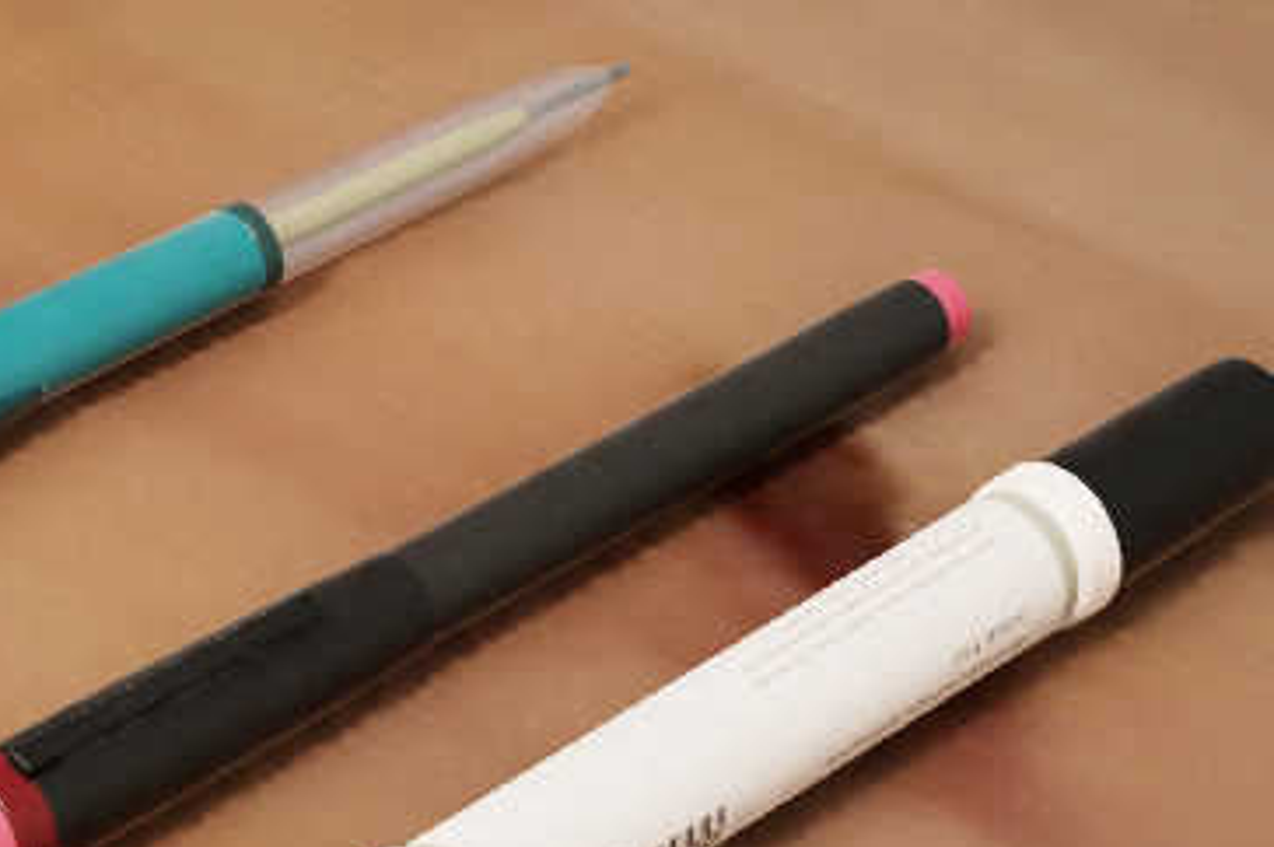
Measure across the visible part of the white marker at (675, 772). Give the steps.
Real size ≈ 1.5 cm
Opposite edges: (635, 707), (718, 842)
Size in pixels = √((718 − 635)² + (842 − 707)²) = 158 px
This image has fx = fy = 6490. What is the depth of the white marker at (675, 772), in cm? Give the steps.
Distance from the camera = focal length × real size / size in pixels = 6490 × 1.5 / 158 = 61.6 cm
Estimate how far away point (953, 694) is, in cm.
65.1
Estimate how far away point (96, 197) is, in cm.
72.3
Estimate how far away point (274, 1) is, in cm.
75.6
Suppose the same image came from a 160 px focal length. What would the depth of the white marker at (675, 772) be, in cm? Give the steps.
Distance from the camera = focal length × real size / size in pixels = 160 × 1.5 / 158 = 1.5 cm
